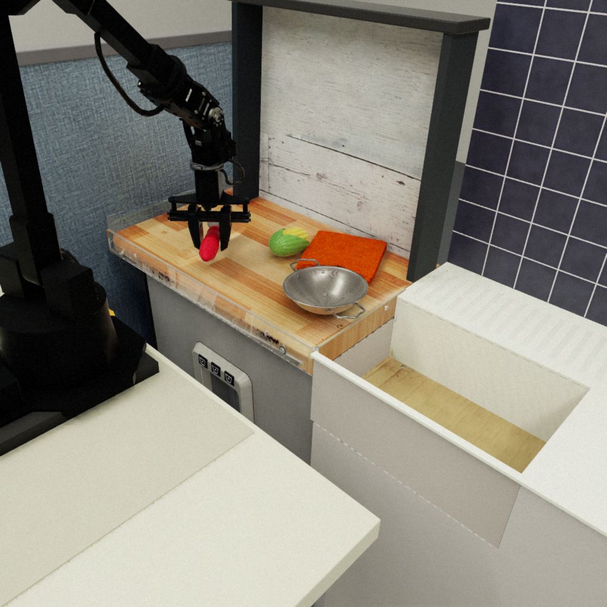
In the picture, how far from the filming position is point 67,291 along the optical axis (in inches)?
19.84

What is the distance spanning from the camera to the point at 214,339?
808 mm

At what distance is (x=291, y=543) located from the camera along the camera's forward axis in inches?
17.26

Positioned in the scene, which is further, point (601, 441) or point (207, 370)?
point (207, 370)

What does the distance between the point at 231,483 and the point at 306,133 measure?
1.824 feet

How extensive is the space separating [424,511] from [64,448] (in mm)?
358

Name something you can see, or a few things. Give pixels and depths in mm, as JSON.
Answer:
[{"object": "silver metal container", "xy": [344, 287], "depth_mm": 716}]

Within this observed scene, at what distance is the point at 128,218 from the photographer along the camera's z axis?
0.893 m

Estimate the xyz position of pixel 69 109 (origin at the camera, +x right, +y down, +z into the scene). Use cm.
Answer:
(-31.0, -25.6, 76.3)

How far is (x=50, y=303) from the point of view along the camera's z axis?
526mm

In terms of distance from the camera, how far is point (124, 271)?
0.931 metres

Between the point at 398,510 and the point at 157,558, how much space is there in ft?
0.970

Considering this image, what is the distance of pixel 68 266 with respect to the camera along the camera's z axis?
1.700 ft

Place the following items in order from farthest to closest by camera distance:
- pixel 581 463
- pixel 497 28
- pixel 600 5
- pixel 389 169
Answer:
1. pixel 389 169
2. pixel 497 28
3. pixel 600 5
4. pixel 581 463

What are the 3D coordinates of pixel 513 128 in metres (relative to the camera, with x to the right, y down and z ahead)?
(0.246, -0.206, 0.679)

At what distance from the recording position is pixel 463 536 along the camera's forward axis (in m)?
0.571

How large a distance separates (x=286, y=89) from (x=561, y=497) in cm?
65.3

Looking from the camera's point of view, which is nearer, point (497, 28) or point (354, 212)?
point (497, 28)
